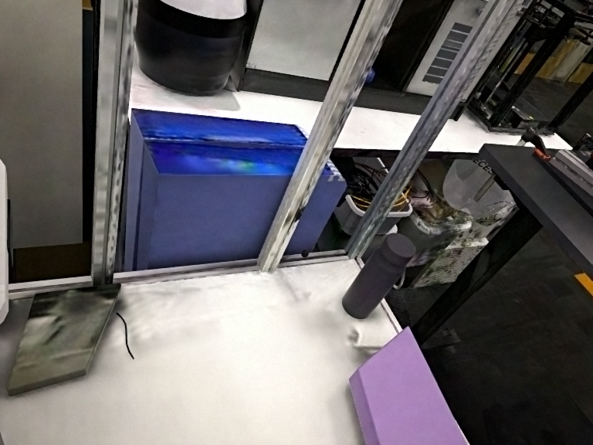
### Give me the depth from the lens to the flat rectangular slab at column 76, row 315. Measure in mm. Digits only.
814

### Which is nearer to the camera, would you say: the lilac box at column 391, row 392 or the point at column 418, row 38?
lilac box at column 391, row 392

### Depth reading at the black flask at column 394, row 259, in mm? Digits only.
916

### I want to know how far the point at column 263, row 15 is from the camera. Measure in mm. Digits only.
1206

